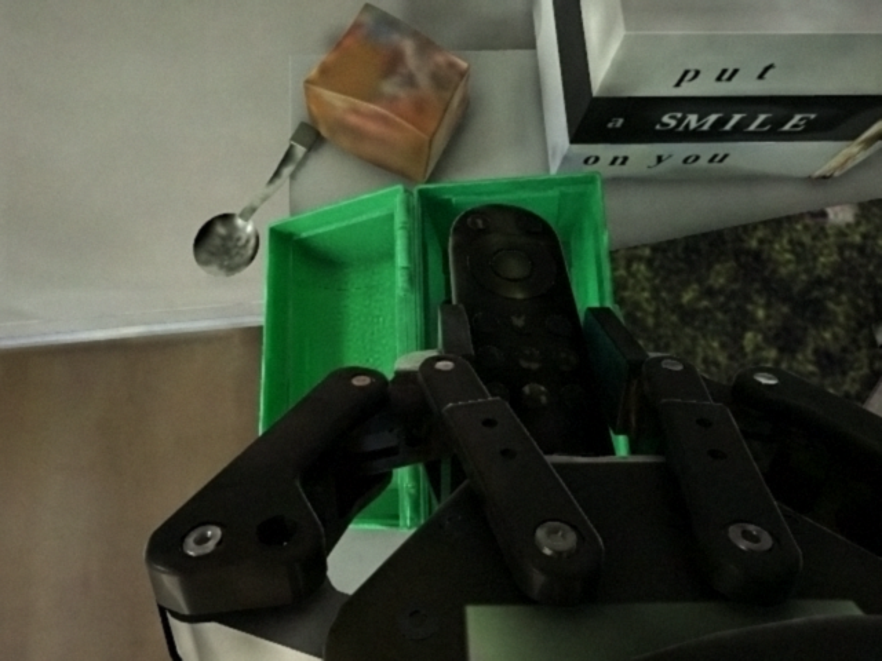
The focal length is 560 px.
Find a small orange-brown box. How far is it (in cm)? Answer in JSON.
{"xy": [390, 69], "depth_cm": 28.0}
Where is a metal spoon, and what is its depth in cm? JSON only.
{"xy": [223, 241], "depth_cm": 28.5}
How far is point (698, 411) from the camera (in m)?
0.10
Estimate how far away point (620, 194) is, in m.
0.31
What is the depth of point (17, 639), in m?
0.77
